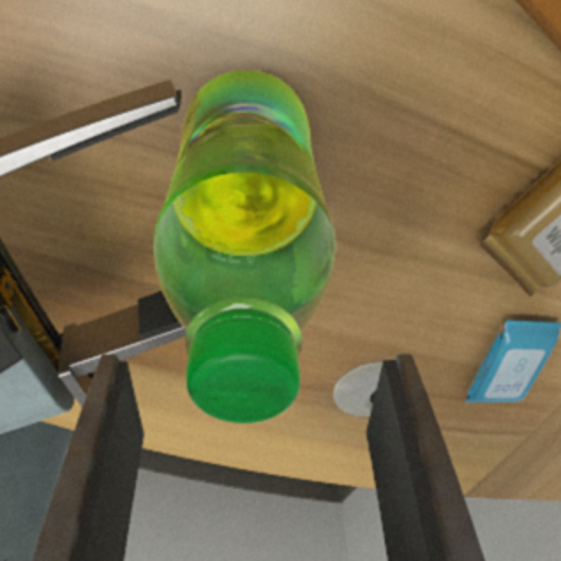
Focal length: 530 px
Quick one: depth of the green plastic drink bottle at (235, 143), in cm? 18 centimeters
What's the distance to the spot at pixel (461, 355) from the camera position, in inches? 16 inches
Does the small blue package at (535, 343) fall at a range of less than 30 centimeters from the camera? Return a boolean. false
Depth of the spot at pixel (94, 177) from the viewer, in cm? 31 centimeters
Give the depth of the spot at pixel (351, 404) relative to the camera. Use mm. 441 millimeters
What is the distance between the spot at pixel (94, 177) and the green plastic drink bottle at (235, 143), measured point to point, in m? 0.16 meters
